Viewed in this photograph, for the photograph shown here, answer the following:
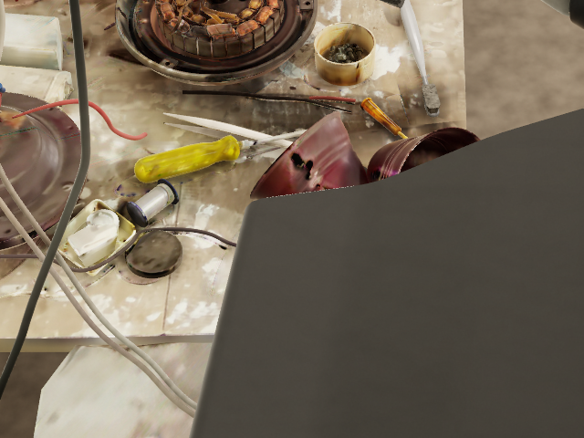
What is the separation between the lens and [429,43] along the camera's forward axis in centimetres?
202.6

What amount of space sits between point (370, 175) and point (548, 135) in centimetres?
67.2

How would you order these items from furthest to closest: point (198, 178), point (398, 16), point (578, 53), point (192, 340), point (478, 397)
1. point (578, 53)
2. point (398, 16)
3. point (198, 178)
4. point (192, 340)
5. point (478, 397)

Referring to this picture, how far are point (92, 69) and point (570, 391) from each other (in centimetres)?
106.0

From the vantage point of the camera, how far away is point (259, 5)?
1.978 m

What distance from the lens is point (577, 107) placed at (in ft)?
9.931

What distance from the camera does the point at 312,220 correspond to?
1263 mm

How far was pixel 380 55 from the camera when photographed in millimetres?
2018

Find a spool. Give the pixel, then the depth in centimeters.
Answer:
(163, 193), 187.8 centimeters

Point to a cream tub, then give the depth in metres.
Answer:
(323,44), 2.012 metres

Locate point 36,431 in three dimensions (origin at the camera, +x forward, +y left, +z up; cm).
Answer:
(153.2, 19.2, -15.9)

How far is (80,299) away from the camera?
1829mm

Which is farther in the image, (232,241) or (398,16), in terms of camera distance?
(398,16)

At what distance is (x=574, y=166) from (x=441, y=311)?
11.3cm

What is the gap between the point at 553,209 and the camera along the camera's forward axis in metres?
1.143

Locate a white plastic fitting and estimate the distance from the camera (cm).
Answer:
[100, 231], 184.7 cm

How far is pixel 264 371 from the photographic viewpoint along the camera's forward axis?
1.193 metres

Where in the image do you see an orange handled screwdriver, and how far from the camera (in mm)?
[397,130], 1938 mm

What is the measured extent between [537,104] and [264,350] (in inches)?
74.25

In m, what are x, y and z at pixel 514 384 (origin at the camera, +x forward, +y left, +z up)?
(1.072, -0.117, -0.087)

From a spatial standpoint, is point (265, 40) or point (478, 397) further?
point (265, 40)

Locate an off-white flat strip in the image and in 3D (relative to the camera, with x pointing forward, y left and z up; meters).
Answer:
(226,129), at (1.943, 0.062, 0.086)

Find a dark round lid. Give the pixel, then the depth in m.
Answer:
[166, 255], 1.850 m
